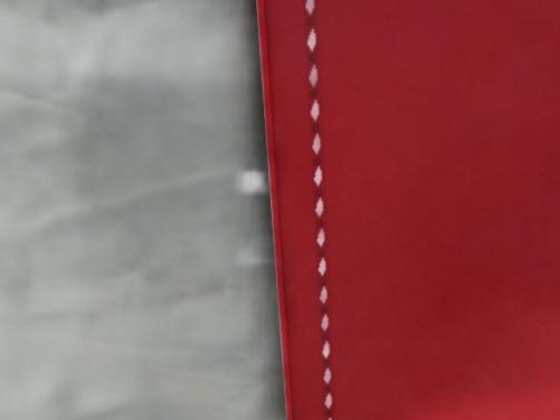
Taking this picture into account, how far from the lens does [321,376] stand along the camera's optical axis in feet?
0.379

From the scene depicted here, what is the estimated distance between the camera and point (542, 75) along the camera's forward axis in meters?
0.103

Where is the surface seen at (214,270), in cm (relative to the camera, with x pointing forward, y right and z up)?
(11.0, -0.6, -0.6)

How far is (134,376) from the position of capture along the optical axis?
114mm

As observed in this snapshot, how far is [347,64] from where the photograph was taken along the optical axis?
99 mm

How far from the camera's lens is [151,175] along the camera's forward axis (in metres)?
0.104

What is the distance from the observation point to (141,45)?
0.321 feet

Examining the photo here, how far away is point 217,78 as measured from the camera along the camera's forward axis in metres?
0.101

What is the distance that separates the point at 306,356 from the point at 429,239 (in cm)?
1.6

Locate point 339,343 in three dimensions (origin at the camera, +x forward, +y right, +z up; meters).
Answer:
(0.114, 0.006, -0.013)

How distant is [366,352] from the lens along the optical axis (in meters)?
0.115

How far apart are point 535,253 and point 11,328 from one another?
0.158 feet

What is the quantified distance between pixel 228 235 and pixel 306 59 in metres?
0.019

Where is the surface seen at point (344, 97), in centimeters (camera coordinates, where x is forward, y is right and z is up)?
(10.1, 0.5, 0.9)

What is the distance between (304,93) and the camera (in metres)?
0.100
